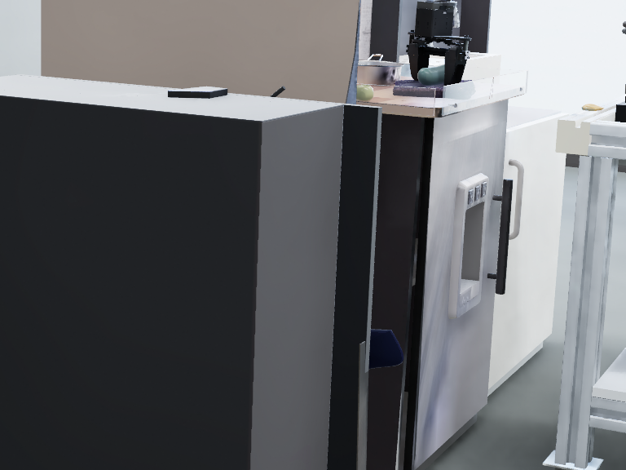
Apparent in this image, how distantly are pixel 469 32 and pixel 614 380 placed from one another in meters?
0.97

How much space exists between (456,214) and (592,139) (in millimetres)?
262

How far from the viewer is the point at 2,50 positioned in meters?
2.15

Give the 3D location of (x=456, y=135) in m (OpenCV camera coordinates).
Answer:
(0.190, -0.133, 1.798)

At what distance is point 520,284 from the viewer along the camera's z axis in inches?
89.27

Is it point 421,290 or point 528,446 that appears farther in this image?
point 528,446

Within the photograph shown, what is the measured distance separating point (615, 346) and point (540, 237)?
0.34 meters

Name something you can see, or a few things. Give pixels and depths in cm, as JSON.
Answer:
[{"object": "appliance door", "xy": [447, 405], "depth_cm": 190.9}, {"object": "flat rectangular slab", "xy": [203, 90], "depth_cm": 148.9}, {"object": "green pickle", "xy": [429, 79], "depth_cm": 177.9}]

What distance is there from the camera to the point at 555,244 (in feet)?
8.06

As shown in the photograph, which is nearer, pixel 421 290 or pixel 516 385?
pixel 421 290

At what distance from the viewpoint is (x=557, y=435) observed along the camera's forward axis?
1697 mm

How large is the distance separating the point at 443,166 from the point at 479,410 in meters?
0.54

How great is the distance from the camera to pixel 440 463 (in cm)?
192.4

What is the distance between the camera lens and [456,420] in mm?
1958

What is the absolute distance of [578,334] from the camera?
167.6 centimetres

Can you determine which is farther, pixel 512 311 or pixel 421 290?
pixel 512 311

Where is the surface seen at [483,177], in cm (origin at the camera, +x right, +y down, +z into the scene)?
(24.0, -8.1, 190.7)

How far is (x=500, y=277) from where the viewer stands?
200.2 centimetres
